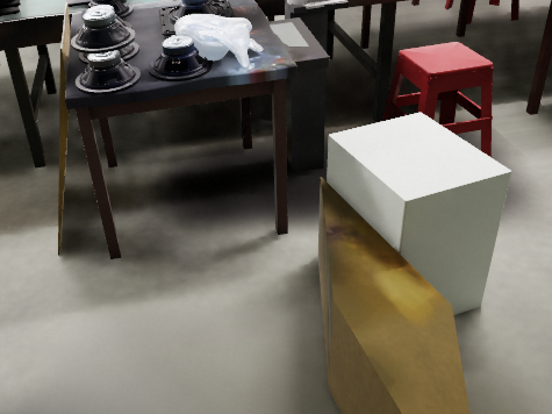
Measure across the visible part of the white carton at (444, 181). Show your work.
Real size ≈ 38.3 cm
Edge pixels: (384, 239), (478, 149)
Size in pixels = √((478 − 384)² + (239 − 149)²) = 130 px
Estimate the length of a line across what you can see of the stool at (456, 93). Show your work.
Real size ≈ 42.0 cm
Edge pixels: (394, 73), (491, 105)
Size in pixels = √((491 − 394)² + (105 − 73)²) = 102 px
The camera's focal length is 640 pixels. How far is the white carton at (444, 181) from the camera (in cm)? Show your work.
Depth = focal length × real size / size in pixels = 640 × 38.3 / 130 = 188.6 cm
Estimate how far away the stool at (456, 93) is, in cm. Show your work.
Depth = focal length × real size / size in pixels = 640 × 42.0 / 102 = 263.5 cm
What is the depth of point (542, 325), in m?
1.938
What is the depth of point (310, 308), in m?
2.068
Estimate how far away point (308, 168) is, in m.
2.777
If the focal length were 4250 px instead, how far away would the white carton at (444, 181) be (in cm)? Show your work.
Depth = focal length × real size / size in pixels = 4250 × 38.3 / 130 = 1252.1 cm
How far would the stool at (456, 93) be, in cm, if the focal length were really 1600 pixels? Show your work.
Depth = focal length × real size / size in pixels = 1600 × 42.0 / 102 = 658.8 cm
